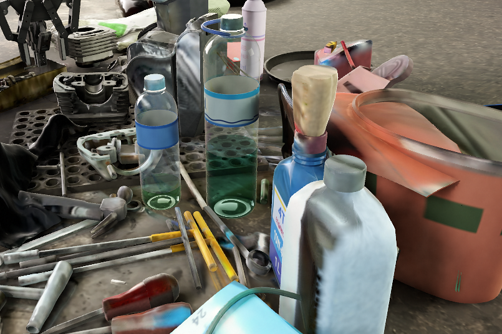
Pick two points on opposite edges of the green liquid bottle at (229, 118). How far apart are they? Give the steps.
True span ≈ 7.6 cm
Edge pixels: (204, 119), (258, 117)
Span in pixels = sqrt((258 - 204)^2 + (119 - 117)^2) = 54 px
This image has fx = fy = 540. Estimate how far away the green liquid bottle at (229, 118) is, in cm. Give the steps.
Distance from the camera = focal length * true span / span in pixels = 540 * 7.6 / 54 = 76.0 cm
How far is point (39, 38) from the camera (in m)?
1.22
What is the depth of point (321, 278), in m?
0.49
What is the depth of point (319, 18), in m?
1.90
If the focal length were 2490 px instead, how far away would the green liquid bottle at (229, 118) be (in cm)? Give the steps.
Distance from the camera = focal length * true span / span in pixels = 2490 * 7.6 / 54 = 350.4 cm
